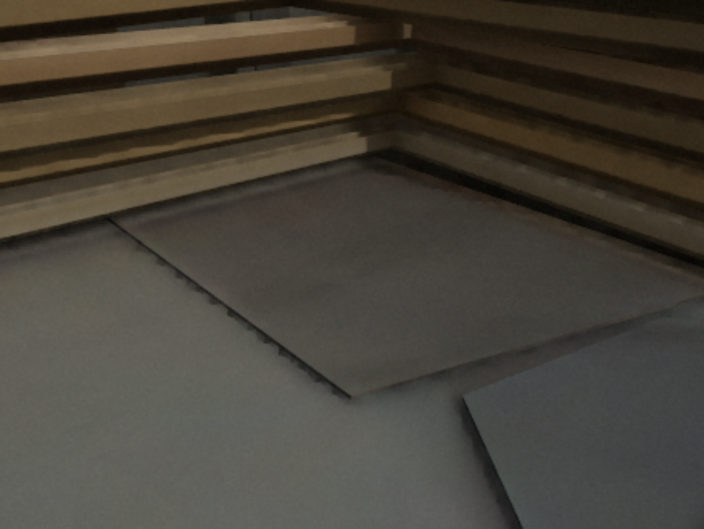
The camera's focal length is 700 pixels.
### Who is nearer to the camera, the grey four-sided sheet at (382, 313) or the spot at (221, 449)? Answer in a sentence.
In the depth comparison of the grey four-sided sheet at (382, 313) and the spot at (221, 449), the closer one is the spot at (221, 449).

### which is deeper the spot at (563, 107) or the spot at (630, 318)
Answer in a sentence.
From the camera's viewpoint, the farther of the spot at (563, 107) and the spot at (630, 318) is the spot at (563, 107).

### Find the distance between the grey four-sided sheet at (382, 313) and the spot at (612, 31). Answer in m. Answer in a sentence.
Going straight from the grey four-sided sheet at (382, 313) to the spot at (612, 31) covers 0.121 m.

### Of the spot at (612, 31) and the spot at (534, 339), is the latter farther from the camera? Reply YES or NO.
NO

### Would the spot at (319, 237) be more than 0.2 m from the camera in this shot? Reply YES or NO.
YES

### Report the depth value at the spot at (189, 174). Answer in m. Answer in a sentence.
The scene depth at the spot at (189, 174) is 0.253 m.

